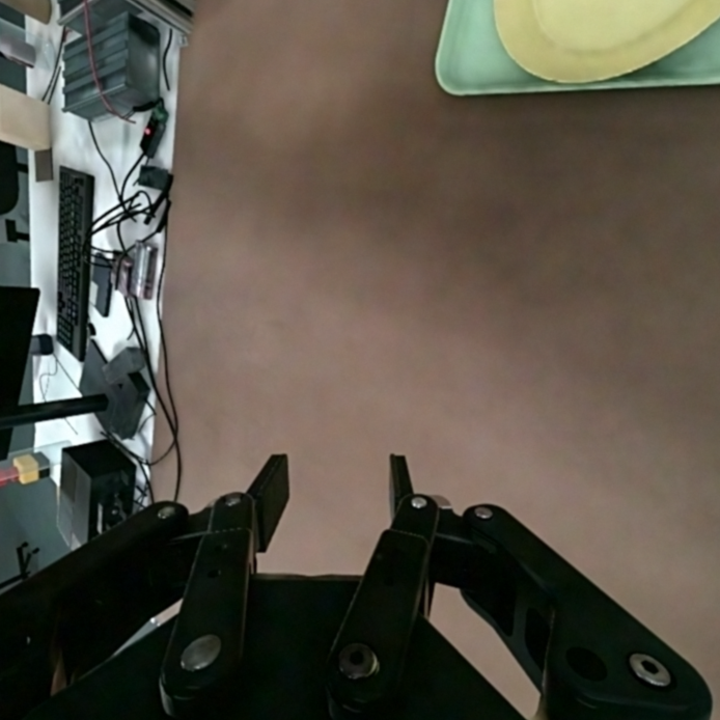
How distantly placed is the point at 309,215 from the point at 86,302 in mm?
698

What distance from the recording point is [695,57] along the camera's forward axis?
10.23 inches

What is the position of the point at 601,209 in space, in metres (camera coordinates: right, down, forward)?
(0.201, -0.126, 0.300)

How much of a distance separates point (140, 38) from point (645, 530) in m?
0.933

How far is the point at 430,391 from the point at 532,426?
10.8cm

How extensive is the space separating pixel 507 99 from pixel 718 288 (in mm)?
236

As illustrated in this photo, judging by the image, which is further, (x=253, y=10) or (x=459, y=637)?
(x=253, y=10)

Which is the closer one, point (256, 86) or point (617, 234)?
point (617, 234)

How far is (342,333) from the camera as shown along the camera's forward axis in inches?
17.96

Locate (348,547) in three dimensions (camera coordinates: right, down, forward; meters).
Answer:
(-0.016, 0.257, 0.487)

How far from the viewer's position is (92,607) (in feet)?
0.287

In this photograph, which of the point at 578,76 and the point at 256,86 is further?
the point at 256,86

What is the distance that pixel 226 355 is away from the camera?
587 millimetres

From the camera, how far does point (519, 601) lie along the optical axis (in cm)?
8.4

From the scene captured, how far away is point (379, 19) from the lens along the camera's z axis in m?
0.389

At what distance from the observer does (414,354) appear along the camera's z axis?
0.405 m

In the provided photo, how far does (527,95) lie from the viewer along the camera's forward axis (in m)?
0.321
